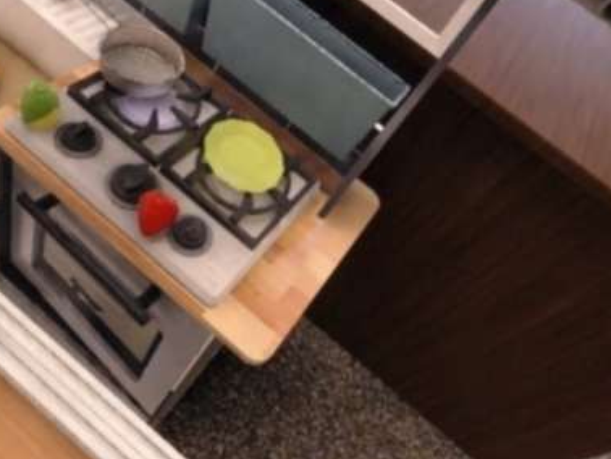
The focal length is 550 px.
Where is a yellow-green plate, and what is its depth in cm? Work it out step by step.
Location: (261, 160)
Opposite edges: (208, 133), (279, 178)
Apparent size = √((279 - 208)² + (178 - 133)²) = 84 px
Physical size ≈ 9.5 cm
Distance = focal length × physical size / apparent size = 550 × 9.5 / 84 = 62.2 cm
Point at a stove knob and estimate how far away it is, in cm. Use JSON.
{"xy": [126, 185], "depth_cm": 55.4}
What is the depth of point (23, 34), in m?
0.738
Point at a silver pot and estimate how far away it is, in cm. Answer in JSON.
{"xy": [136, 52], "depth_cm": 67.5}
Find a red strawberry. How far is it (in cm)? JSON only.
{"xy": [154, 214], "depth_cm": 53.4}
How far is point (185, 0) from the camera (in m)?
0.664
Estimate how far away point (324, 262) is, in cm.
63.1
